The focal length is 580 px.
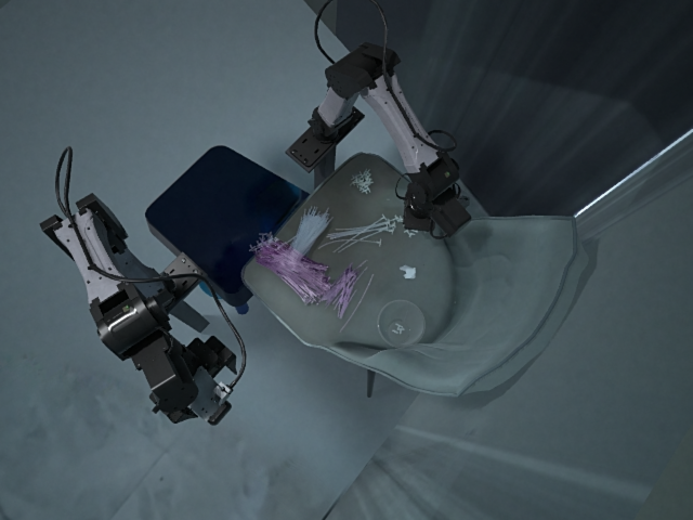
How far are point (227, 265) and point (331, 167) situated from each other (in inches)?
16.54

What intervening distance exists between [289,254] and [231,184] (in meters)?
0.311

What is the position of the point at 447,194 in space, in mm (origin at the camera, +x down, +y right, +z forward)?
(-127, 196, 1114)

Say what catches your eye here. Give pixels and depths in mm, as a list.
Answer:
- clear bowl (406, 308): 1315 mm

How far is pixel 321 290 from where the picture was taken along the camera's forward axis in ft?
4.349

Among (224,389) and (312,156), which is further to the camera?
(312,156)

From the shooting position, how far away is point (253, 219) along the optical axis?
1.484m

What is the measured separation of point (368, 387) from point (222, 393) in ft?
2.737

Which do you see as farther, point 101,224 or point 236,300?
point 236,300

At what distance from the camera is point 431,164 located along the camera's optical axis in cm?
105.0

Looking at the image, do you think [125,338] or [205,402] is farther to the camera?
[205,402]

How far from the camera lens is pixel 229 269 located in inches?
57.03

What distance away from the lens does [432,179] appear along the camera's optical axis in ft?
3.461

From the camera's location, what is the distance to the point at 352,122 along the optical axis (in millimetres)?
1445

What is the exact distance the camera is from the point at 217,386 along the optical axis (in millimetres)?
857

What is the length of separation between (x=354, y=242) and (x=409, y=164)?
351mm

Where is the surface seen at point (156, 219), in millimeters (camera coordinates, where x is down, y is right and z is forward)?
(-104, -485, 1470)

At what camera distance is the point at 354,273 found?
1345mm
